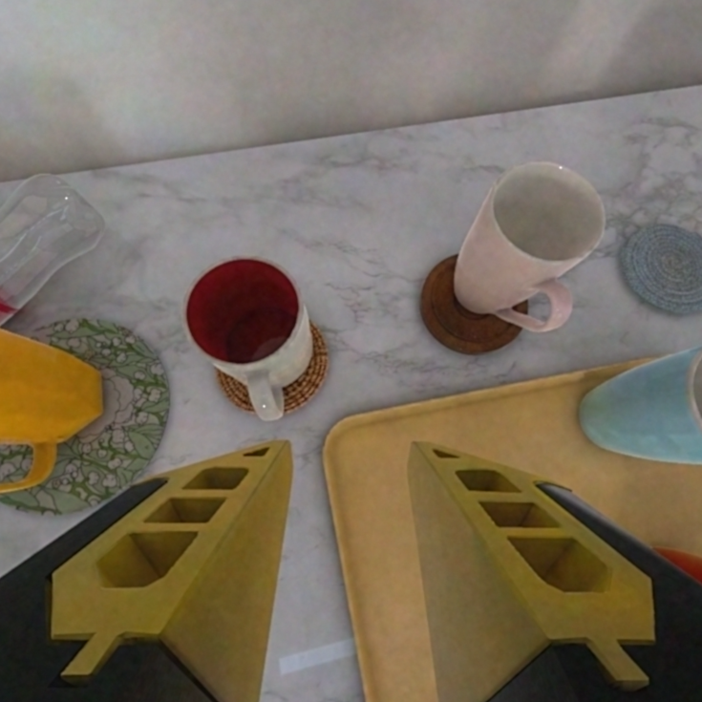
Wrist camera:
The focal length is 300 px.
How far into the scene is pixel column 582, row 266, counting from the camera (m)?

~0.340 m

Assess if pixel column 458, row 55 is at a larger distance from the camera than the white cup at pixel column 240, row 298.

yes

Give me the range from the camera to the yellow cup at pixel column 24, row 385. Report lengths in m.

~0.197 m

